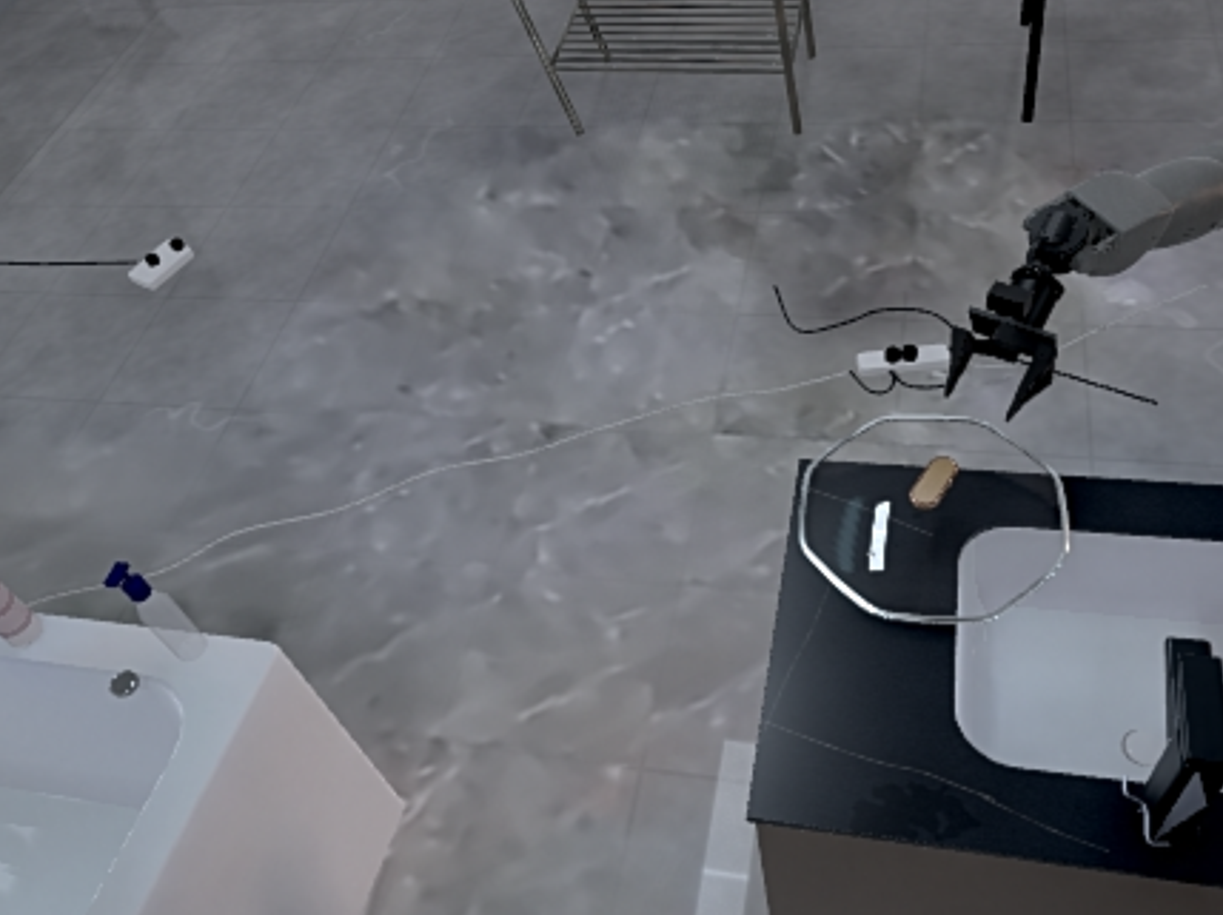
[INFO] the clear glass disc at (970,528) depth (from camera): 121 centimetres
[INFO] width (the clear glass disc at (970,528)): 31 centimetres
